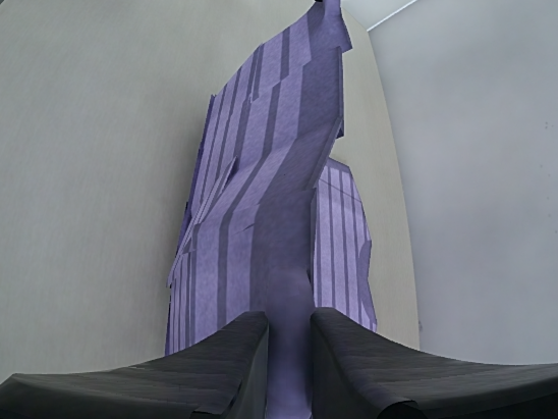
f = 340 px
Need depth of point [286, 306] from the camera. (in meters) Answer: I'd estimate 0.074 meters.
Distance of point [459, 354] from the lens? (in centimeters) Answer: Estimated at 45.6 centimeters.
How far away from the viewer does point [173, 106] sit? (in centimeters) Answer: It's roughly 32.2 centimeters from the lens.
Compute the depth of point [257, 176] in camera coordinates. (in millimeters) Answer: Its depth is about 168 millimeters.
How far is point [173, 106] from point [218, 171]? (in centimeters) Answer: Roughly 13.7 centimeters.
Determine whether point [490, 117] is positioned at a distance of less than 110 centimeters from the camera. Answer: yes
